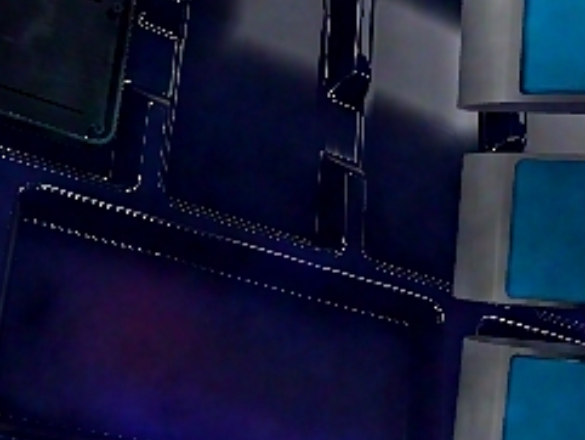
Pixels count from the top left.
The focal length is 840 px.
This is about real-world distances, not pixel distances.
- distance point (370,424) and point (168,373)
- That's roughly 7.8 centimeters.
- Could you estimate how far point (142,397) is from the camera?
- Looks like 24.2 centimeters.
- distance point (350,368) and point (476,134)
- My estimate is 12.1 centimeters.
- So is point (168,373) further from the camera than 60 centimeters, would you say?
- Nope.
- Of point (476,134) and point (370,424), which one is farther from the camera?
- Probably point (476,134).
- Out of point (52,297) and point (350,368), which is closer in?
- It's point (52,297).
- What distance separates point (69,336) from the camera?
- 23.4 centimeters from the camera.
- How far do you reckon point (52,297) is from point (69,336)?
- I'd say 1.2 centimeters.
